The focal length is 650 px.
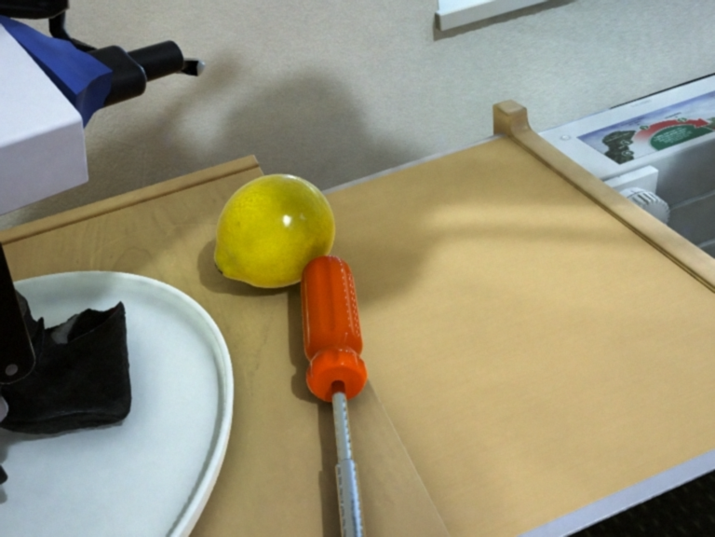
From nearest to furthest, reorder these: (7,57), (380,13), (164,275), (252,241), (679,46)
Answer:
(7,57) < (252,241) < (164,275) < (380,13) < (679,46)

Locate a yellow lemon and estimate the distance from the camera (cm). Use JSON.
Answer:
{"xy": [281, 232], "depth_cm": 36.1}

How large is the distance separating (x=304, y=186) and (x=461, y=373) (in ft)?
0.46

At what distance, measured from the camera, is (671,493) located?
1007mm

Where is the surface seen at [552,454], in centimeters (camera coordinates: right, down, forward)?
(9.7, 9.2, 32.2)

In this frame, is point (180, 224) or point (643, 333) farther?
point (180, 224)

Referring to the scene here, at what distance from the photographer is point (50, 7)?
177mm

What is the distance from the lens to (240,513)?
28.2cm

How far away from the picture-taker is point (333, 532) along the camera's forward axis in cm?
26.8

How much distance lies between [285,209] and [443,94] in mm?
377

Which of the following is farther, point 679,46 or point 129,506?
point 679,46

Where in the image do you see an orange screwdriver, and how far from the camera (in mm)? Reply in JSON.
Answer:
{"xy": [342, 323], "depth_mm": 324}

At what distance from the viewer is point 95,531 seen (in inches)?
10.90

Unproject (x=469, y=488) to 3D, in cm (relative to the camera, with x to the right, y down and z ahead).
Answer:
(5.4, 10.6, 31.5)

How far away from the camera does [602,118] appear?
2.466 feet

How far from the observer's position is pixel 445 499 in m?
0.31

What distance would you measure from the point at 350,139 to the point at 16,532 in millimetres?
487

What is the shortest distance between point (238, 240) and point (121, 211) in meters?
0.19

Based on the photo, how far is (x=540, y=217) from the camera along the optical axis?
0.48m
